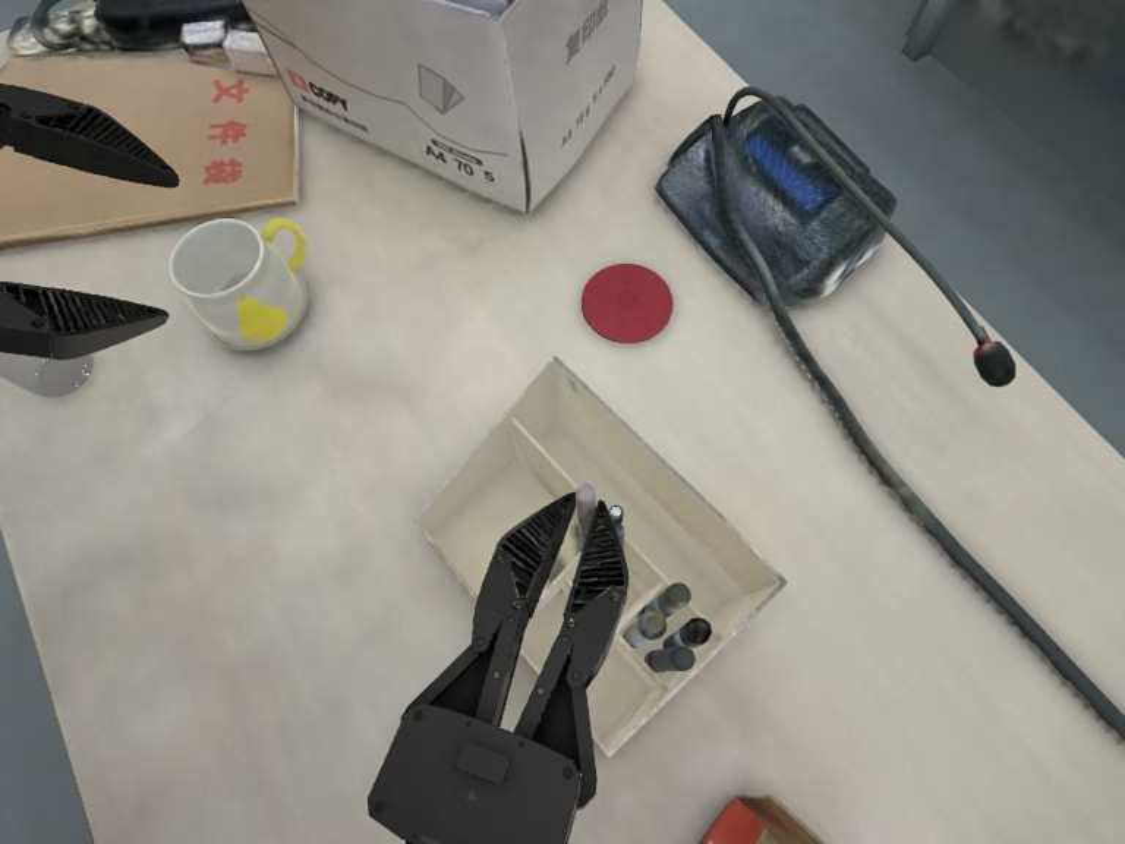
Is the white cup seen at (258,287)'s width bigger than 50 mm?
Yes
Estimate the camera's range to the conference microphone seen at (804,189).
Approximately 606 mm.
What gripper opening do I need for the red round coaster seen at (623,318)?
Just about 91 mm.
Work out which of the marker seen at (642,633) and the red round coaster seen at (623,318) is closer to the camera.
The marker.
